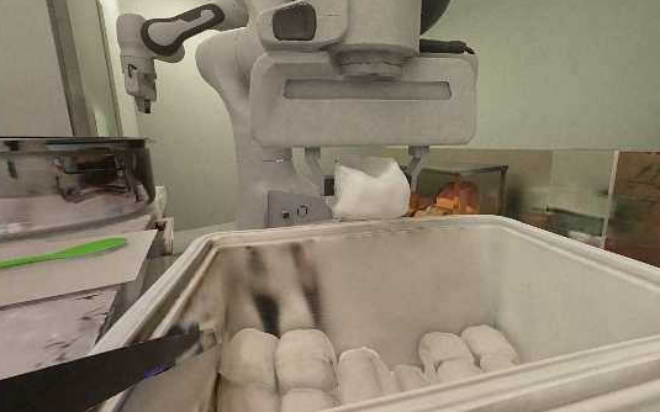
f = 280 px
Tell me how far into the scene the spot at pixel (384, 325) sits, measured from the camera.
Roughly 440 millimeters.
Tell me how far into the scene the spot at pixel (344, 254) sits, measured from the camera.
Roughly 412 millimeters.
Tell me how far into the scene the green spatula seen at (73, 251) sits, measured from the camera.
Roughly 557 millimeters.
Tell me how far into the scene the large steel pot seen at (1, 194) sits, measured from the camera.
Roughly 621 millimeters.
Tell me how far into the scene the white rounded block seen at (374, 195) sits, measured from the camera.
Roughly 225 millimeters.
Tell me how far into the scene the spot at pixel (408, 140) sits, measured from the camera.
Roughly 238 millimeters.
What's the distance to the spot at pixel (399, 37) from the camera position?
Roughly 193 millimeters.
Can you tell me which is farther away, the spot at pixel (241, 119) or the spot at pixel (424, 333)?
The spot at pixel (241, 119).
